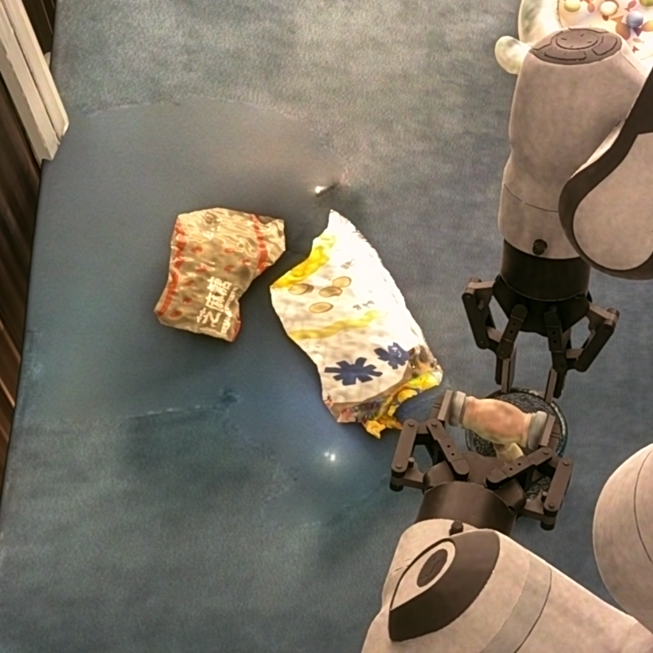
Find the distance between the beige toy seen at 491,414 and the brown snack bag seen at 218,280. 0.38 m
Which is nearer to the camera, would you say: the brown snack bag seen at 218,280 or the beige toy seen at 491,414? the beige toy
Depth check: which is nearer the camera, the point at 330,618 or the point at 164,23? the point at 330,618
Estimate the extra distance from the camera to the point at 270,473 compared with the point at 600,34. 0.30 m
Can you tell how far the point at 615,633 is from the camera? 1.33 m
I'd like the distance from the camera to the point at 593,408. 1.77 m
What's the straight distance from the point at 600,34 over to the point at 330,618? 0.58 m
